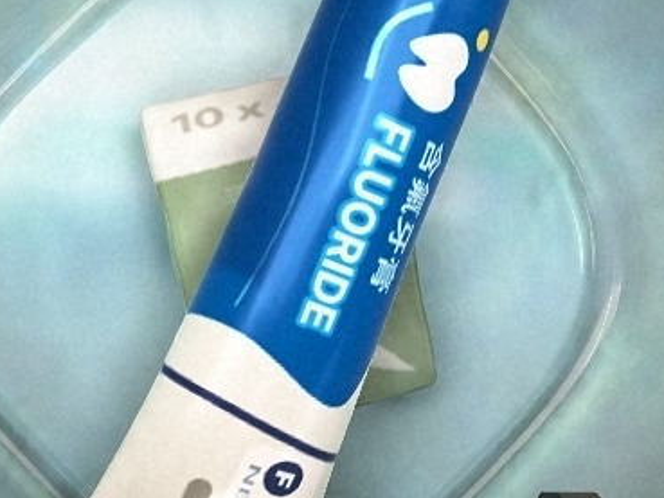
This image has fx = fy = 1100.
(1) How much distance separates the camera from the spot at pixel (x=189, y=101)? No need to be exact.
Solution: approximately 10 inches
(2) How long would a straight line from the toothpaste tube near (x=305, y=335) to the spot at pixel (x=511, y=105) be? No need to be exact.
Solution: approximately 4 inches
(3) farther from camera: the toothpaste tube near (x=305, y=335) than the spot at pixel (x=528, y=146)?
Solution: no
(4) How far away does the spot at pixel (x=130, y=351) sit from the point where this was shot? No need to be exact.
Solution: approximately 10 inches
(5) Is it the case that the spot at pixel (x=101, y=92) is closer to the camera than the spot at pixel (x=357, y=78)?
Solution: no
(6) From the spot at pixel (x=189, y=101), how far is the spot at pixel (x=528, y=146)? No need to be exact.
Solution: approximately 3 inches
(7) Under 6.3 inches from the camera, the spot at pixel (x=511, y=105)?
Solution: no
